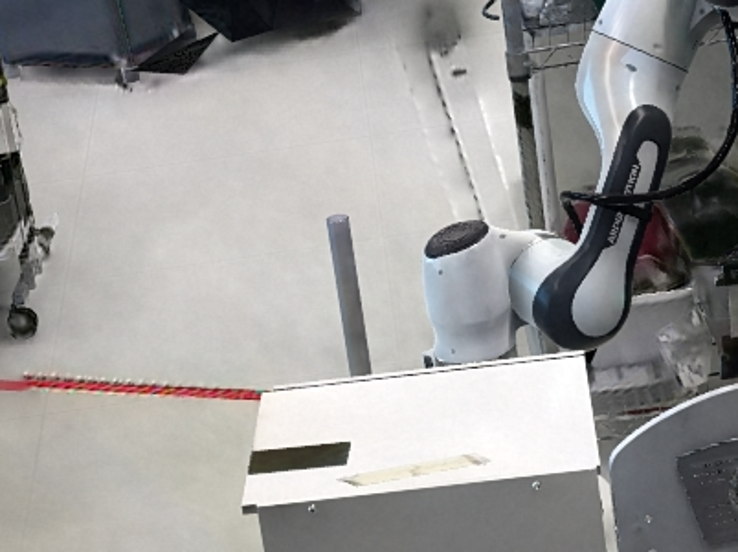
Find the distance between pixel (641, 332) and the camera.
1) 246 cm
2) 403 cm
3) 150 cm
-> 2
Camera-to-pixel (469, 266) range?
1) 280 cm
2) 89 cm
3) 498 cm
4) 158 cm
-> 1
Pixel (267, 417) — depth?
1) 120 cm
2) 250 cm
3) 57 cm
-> 2
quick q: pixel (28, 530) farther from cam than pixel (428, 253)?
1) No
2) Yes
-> 2
